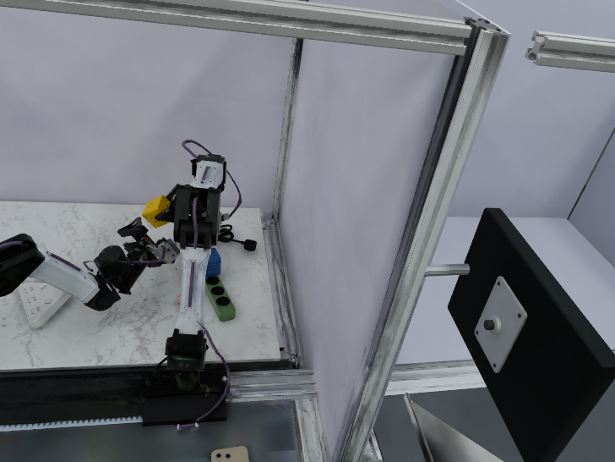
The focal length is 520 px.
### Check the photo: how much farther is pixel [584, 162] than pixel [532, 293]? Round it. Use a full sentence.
Taking pixel [532, 293] as the reference, pixel [584, 162] is farther away by 1.4 m.

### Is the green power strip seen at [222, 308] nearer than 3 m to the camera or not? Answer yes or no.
yes

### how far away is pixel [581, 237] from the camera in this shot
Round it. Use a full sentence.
The z-distance from the camera to pixel [581, 237] is 2.0 m.

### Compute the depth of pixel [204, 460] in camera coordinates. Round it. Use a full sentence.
The camera's distance to pixel [204, 460] comes out to 1.1 m.

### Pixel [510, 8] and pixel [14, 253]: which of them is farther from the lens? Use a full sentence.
Comparing pixel [510, 8] with pixel [14, 253], the object at greater depth is pixel [510, 8].

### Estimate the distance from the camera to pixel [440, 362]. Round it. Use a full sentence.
The depth of pixel [440, 362] is 1.4 m.

